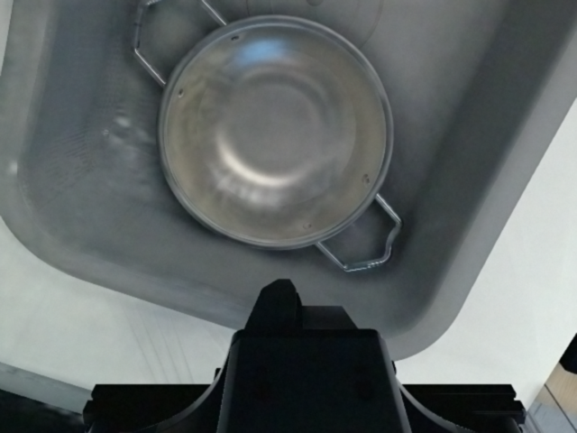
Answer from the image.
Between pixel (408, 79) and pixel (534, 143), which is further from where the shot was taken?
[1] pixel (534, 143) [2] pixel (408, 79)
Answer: [2]
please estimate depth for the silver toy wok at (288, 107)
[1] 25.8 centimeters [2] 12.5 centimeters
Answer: [1]
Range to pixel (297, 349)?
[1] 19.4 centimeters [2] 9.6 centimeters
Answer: [2]
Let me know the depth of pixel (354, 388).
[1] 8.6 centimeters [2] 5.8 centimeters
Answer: [1]
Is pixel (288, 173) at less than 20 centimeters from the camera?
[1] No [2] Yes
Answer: [1]
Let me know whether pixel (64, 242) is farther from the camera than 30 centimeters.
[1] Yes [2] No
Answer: [2]
